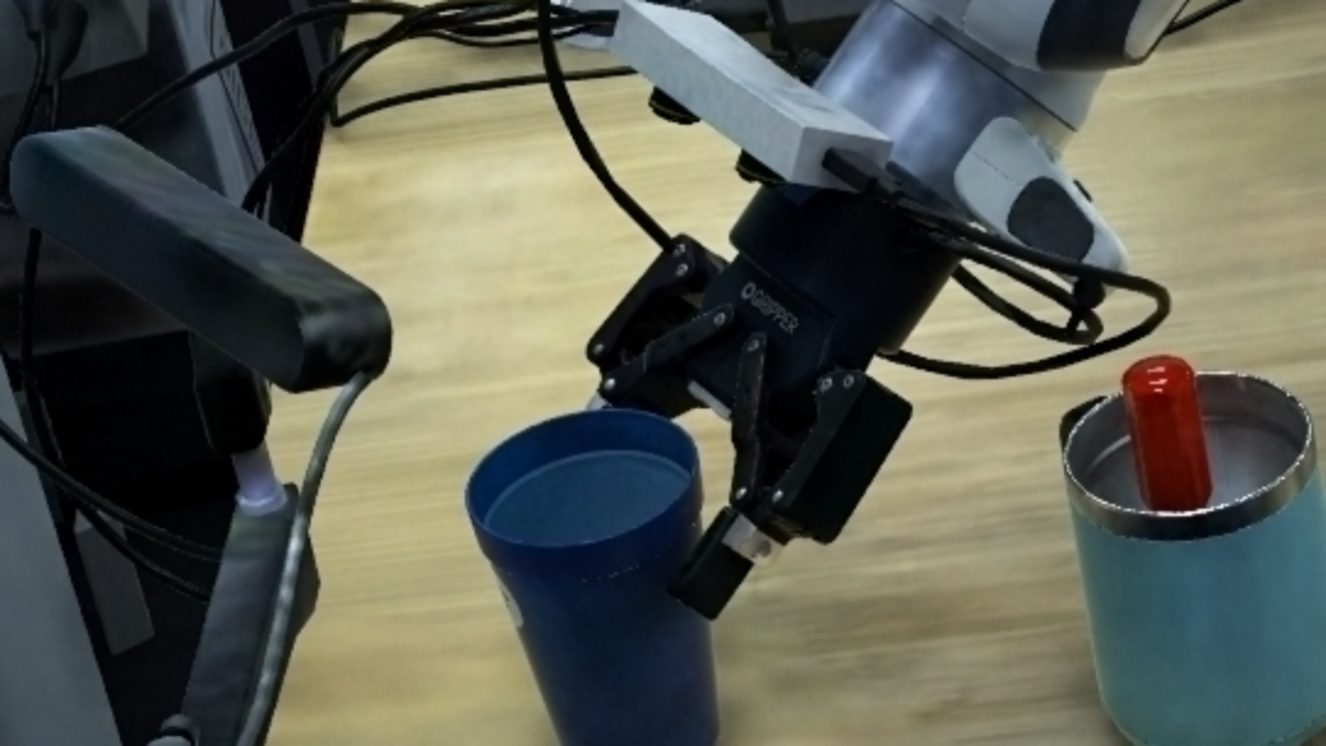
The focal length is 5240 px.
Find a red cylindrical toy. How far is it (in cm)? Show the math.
Location: (1190, 487)
Endpoints: (1130, 440), (1203, 428)
Apparent size = √((1203 - 1130)² + (440 - 428)²) = 74 px
Actual size ≈ 2.5 cm
Distance from the camera = focal length · actual size / apparent size = 5240 · 2.5 / 74 = 177.0 cm
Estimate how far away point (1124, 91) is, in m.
2.24
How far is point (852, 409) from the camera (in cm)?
181.3
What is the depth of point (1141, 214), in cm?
215.9
